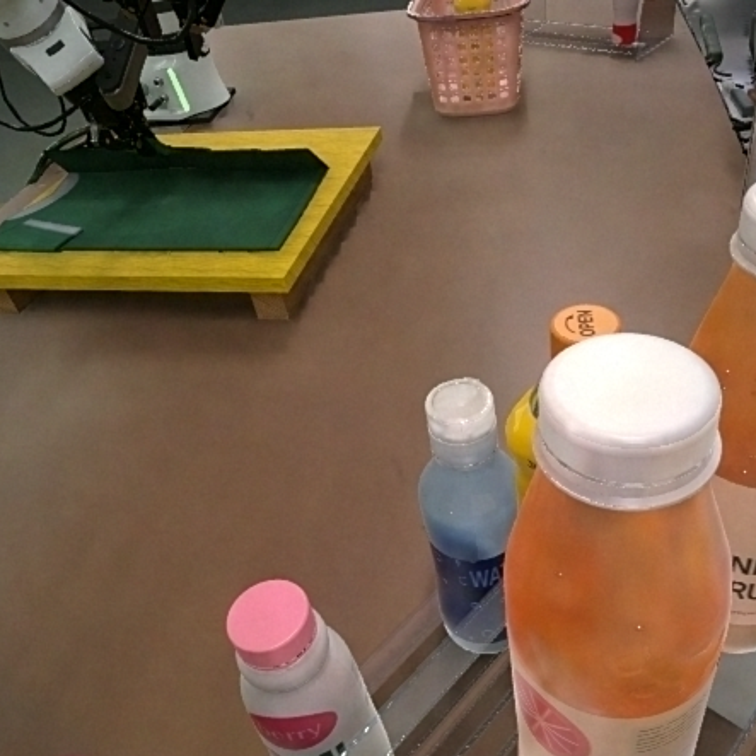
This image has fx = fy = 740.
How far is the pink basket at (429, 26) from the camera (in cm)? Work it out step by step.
Physical span ≈ 17.5 cm
Edge pixels: (468, 13), (468, 117)
Span in the image = 117 - 13 = 104 px
Depth = focal length * physical span / span in the image = 740 * 17.5 / 104 = 124.5 cm
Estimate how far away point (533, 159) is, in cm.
115.6
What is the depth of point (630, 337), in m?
0.17
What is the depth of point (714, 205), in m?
0.99
